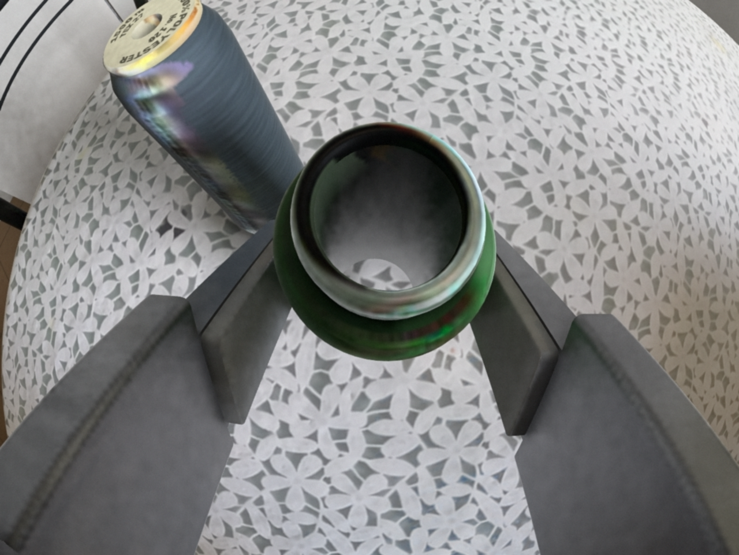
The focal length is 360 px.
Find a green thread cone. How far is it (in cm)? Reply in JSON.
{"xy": [325, 207], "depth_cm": 5.4}
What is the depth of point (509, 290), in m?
0.057
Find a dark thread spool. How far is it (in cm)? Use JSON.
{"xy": [174, 84], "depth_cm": 6.5}
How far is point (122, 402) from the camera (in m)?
0.026
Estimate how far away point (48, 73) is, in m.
0.549
